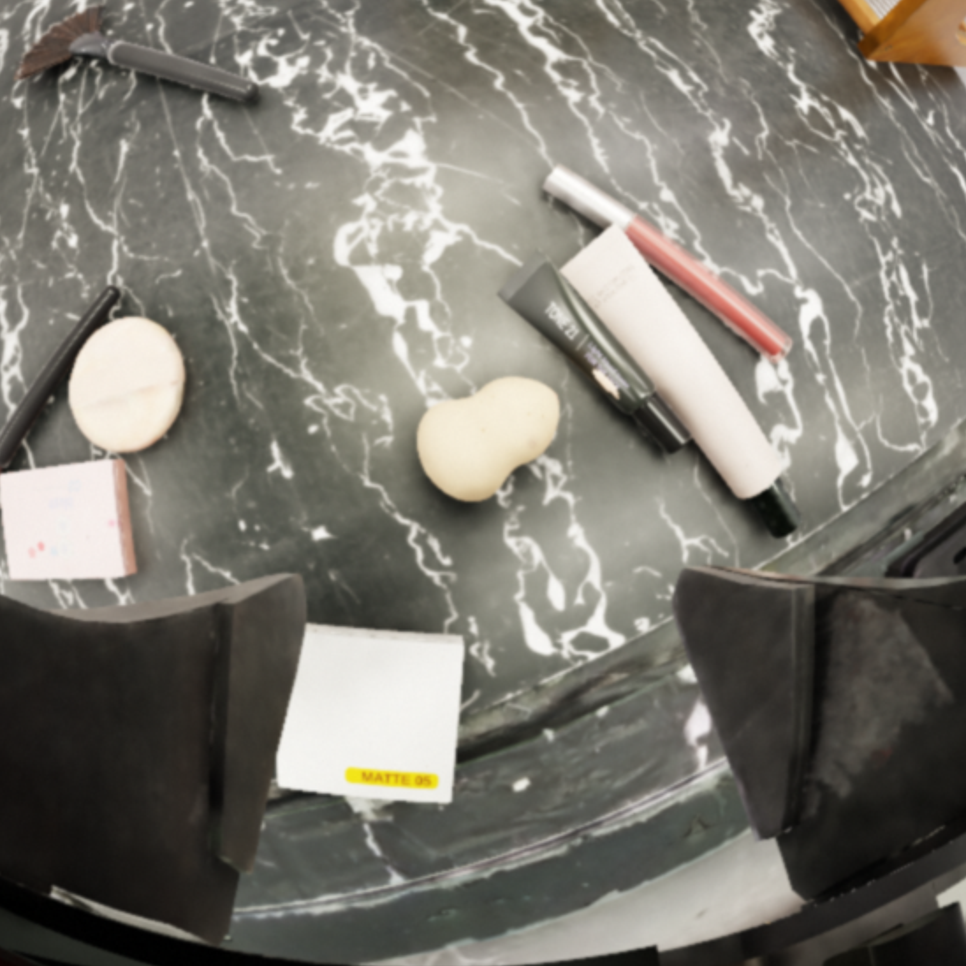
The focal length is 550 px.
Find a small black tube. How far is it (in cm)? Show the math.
Position in the image: (593, 345)
Edges: (516, 271), (646, 401)
Apparent size = √((646 − 516)² + (401 − 271)²) = 184 px
Actual size ≈ 7.4 cm
Depth = focal length × actual size / apparent size = 550 × 7.4 / 184 = 22.1 cm
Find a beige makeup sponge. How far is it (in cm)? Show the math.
Position in the image: (491, 428)
Edges: (424, 466), (559, 411)
Apparent size = √((559 − 424)² + (466 − 411)²) = 146 px
Actual size ≈ 5.4 cm
Depth = focal length × actual size / apparent size = 550 × 5.4 / 146 = 20.3 cm
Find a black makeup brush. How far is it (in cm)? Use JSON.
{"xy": [81, 30], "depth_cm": 21.8}
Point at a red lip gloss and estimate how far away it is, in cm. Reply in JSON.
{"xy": [671, 261], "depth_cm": 21.2}
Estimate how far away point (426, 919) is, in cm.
21.8
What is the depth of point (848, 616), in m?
0.067
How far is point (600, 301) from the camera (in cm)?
21.6
